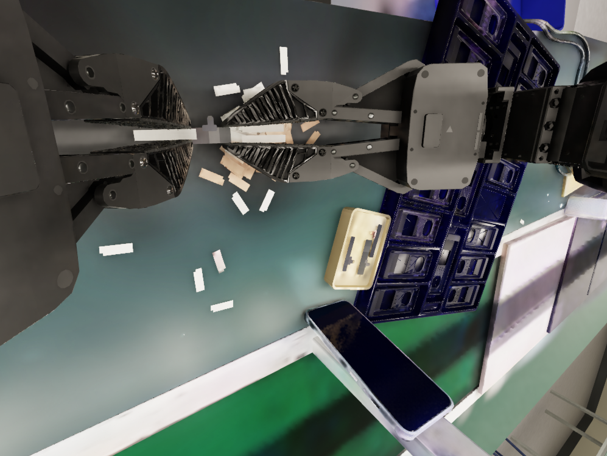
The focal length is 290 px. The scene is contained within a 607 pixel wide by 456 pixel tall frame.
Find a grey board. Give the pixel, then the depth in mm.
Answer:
(578,283), 1016 mm

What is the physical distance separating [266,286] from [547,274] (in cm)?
84.4

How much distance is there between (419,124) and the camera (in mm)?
193

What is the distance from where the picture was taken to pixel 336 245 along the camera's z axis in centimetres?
35.4

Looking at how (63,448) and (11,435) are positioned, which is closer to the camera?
(11,435)

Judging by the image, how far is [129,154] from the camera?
11.2 cm

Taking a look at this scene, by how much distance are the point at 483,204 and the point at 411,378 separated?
36.3 centimetres

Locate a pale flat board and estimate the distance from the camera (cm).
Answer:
(520, 326), 80.8 cm

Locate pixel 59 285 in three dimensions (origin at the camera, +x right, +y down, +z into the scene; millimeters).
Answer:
(-60, 14, 68)

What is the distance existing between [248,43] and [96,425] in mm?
355

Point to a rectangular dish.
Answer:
[360,225]

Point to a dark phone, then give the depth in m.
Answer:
(371, 370), 0.300 m

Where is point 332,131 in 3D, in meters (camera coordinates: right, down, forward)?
(0.030, -0.105, 0.317)

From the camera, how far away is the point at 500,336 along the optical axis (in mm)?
739

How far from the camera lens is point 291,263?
1.085 ft

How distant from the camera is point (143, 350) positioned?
0.847 feet

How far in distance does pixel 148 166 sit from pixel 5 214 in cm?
7.5

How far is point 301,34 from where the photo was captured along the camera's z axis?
26.7cm

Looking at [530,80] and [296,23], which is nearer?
[296,23]

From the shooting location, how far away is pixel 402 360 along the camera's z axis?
0.32 m

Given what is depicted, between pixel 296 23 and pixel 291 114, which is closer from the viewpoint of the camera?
pixel 291 114
